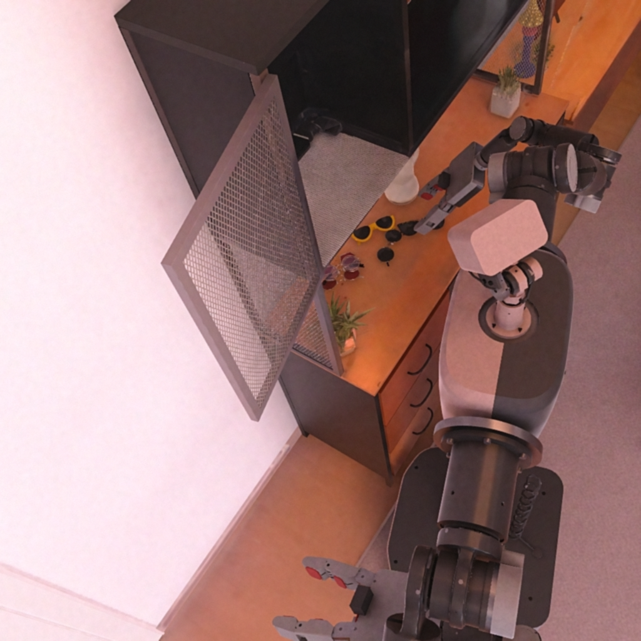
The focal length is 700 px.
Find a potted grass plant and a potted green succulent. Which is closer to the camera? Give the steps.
Potted grass plant: at (506, 99), depth ~ 221.0 cm
Potted green succulent: at (340, 328), depth ~ 184.6 cm
Compare the depths: 184.6 < 221.0
Closer to the camera: potted green succulent
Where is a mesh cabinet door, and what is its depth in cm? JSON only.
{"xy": [194, 218], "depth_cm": 90.9}
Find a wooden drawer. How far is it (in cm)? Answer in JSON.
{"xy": [409, 438], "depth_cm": 239.3}
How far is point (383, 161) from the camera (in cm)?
161.2
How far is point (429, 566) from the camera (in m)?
0.977
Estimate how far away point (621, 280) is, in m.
2.811
